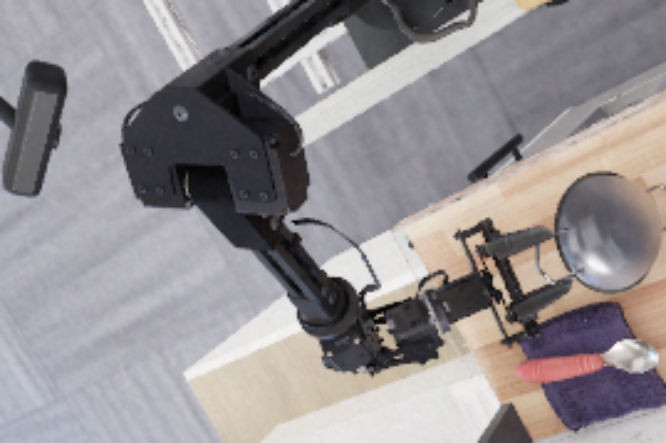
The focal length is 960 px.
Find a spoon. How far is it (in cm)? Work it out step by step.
Pixel: (640, 352)
Endpoints: (515, 369), (655, 352)
Apparent size = sqrt((655 - 515)**2 + (369 - 352)**2) = 141 px
Real size ~ 12.9 cm
Distance from the camera = focal length * real size / apparent size = 960 * 12.9 / 141 = 87.8 cm
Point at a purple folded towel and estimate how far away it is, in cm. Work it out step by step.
Pixel: (612, 392)
Endpoints: (552, 409), (660, 377)
Apparent size = sqrt((660 - 552)**2 + (409 - 377)**2) = 113 px
Real size ~ 10.5 cm
Distance from the camera = focal length * real size / apparent size = 960 * 10.5 / 113 = 89.2 cm
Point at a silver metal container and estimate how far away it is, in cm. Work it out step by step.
Pixel: (622, 219)
Endpoints: (580, 284), (633, 182)
Apparent size = sqrt((633 - 580)**2 + (284 - 182)**2) = 115 px
Real size ~ 8.8 cm
Distance from the camera = focal length * real size / apparent size = 960 * 8.8 / 115 = 73.5 cm
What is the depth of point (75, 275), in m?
1.991
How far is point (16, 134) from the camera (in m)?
0.589
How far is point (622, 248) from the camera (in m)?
0.726
